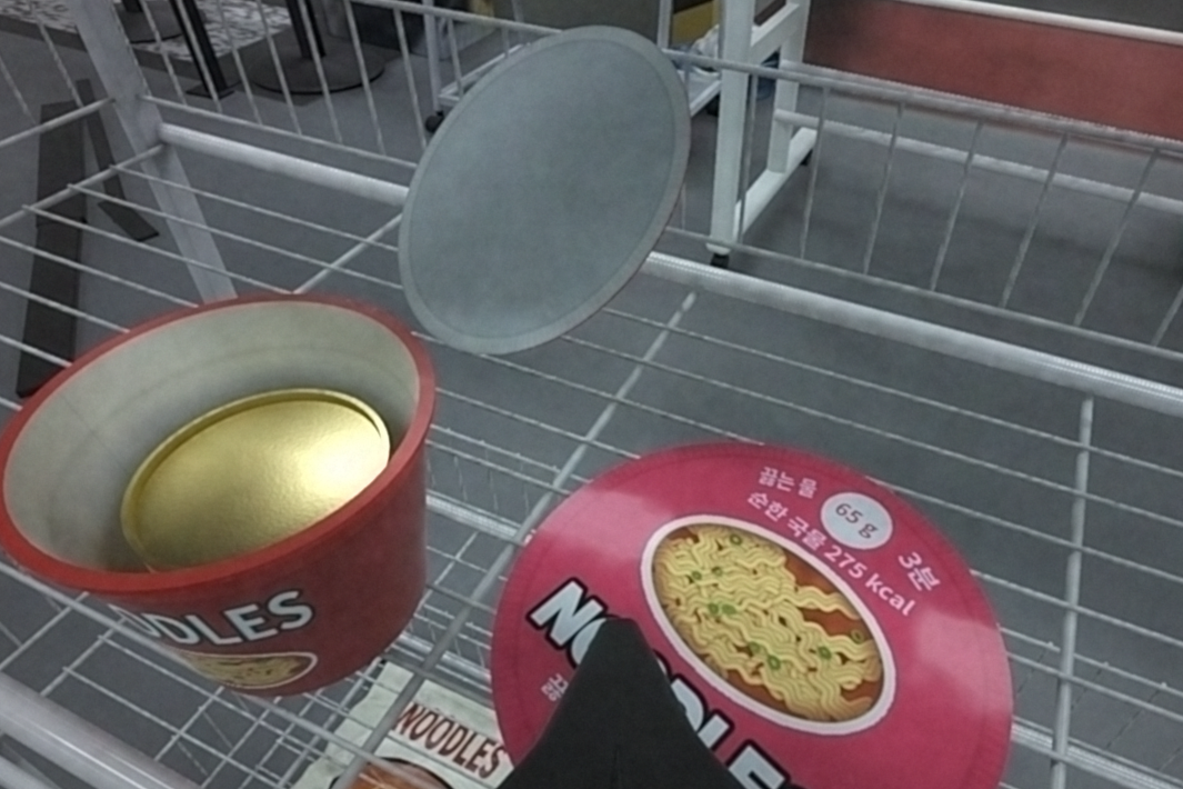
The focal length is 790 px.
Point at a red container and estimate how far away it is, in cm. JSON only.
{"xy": [267, 626], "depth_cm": 17.6}
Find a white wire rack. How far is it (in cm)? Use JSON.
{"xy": [109, 767], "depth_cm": 18.7}
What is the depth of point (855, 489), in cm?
17.2
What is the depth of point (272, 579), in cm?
16.4
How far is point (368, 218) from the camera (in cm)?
147.7
